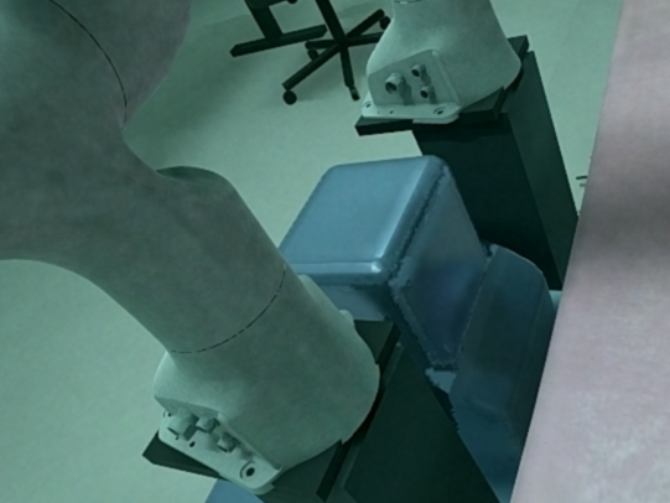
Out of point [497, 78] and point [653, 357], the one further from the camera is point [497, 78].
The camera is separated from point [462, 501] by 69 cm.
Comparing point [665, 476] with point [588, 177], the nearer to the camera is point [665, 476].
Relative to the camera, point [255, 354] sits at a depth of 48 cm.
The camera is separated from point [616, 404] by 45 cm.
